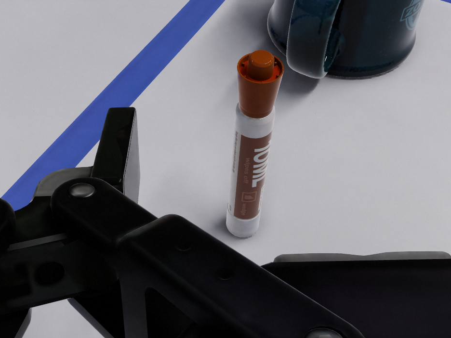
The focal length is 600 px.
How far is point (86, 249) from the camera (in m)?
0.114
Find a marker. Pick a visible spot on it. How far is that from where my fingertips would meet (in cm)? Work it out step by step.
Where the fingertips would meet: at (292, 115), depth ≈ 17.0 cm
Marker: at (248, 200), depth ≈ 30.0 cm
Forward = object depth - fingertip depth = 30.0 - 17.0 = 13.0 cm
Right of the fingertips ≈ 0.2 cm
Down from the fingertips ≈ 3.0 cm
Distance = sqrt(forward^2 + right^2 + down^2) = sqrt(13.0^2 + 0.2^2 + 3.0^2) = 13.3 cm
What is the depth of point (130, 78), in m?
0.409
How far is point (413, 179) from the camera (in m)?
0.351
